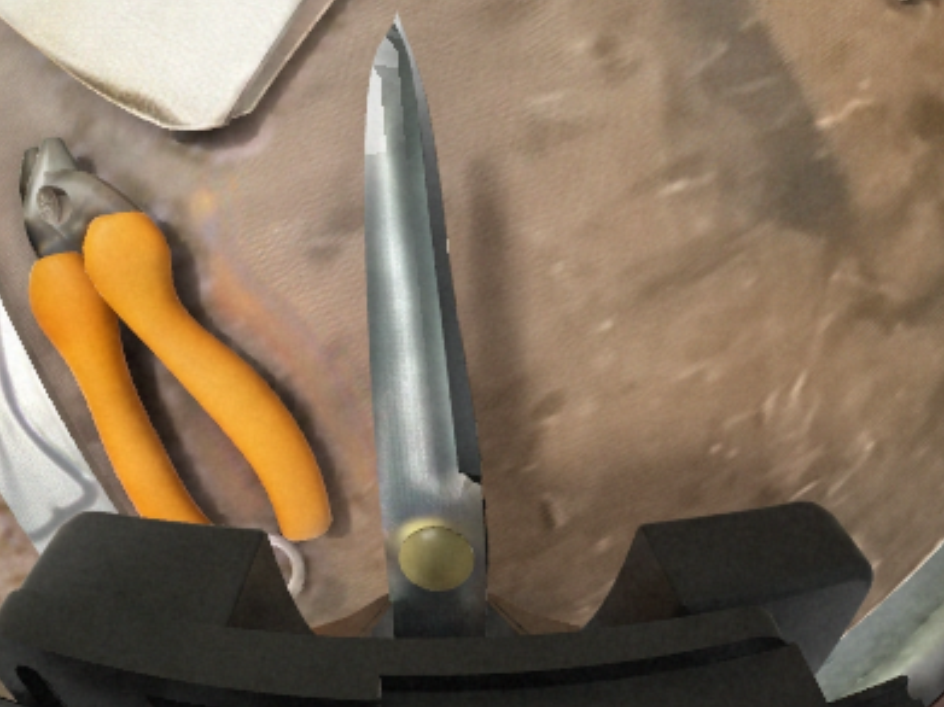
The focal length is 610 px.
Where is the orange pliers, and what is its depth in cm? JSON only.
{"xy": [97, 225], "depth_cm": 15.6}
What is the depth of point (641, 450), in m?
0.190
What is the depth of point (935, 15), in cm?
18.7
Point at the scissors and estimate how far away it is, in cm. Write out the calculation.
Pixel: (433, 363)
Edge pixels: (369, 331), (458, 322)
Size in the image = sqrt((458 - 369)^2 + (331 - 322)^2) = 89 px
Actual size ≈ 1.9 cm
Distance = focal length * actual size / size in the image = 610 * 1.9 / 89 = 13.0 cm
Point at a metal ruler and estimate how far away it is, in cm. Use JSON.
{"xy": [59, 471], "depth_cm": 17.6}
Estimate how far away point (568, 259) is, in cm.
18.6
